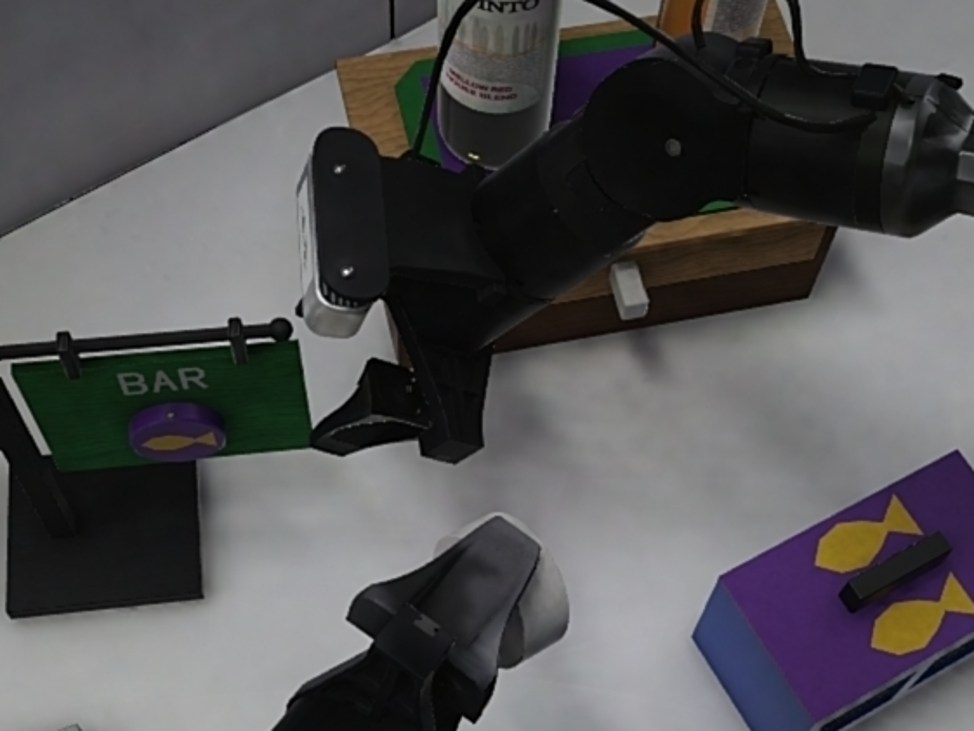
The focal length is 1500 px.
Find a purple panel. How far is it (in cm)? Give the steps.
Pixel: (898, 547)
Endpoints: (845, 507), (931, 656)
Apparent size = sqrt((931 - 845)^2 + (656 - 507)^2) = 172 px
Physical size: about 8.4 cm
Depth = focal length * physical size / apparent size = 1500 * 8.4 / 172 = 73.3 cm
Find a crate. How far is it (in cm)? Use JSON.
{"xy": [778, 721], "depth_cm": 74.4}
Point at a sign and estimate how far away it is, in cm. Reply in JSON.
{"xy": [117, 553], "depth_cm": 79.5}
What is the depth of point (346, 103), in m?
0.83
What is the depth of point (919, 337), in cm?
90.8
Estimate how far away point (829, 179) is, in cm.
51.5
